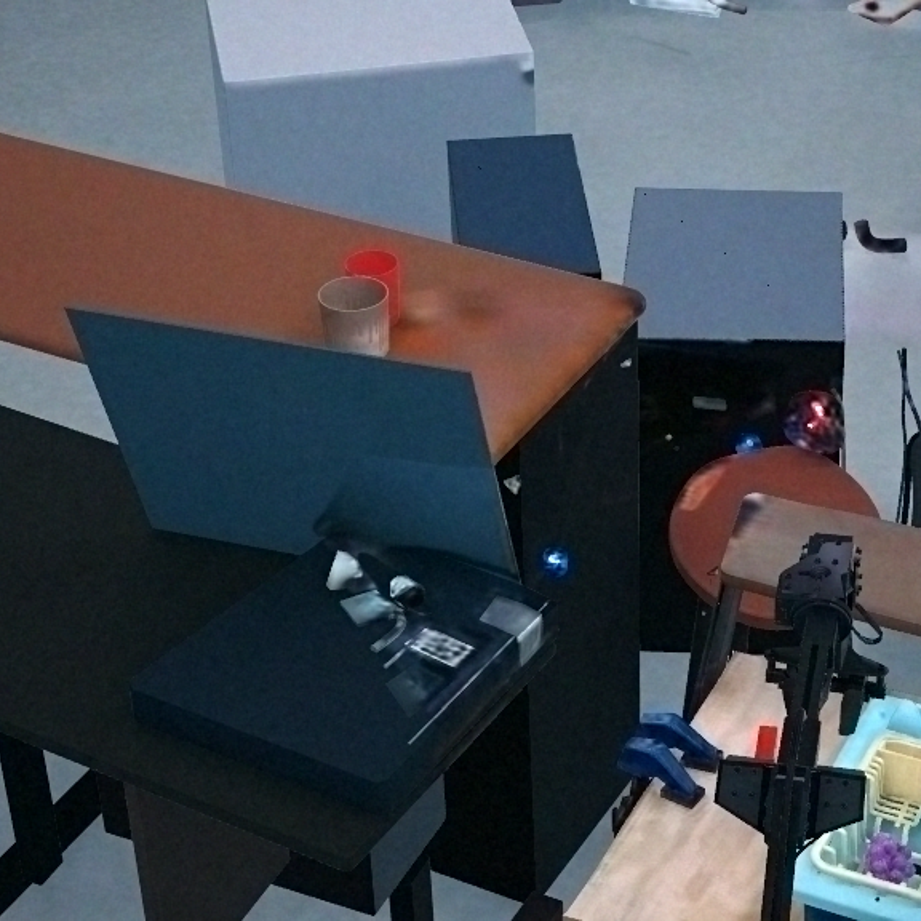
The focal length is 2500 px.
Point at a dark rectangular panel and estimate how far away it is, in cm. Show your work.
Location: (251, 466)
Edge pixels: (291, 342), (371, 813)
Apparent span = √((371 − 291)² + (813 − 342)²) = 478 px
True span ≈ 45.5 cm
Distance from the camera = focal length × true span / apparent span = 2500 × 45.5 / 478 = 238.0 cm
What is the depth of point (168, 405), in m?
2.509
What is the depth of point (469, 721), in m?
2.397
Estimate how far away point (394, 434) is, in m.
2.436
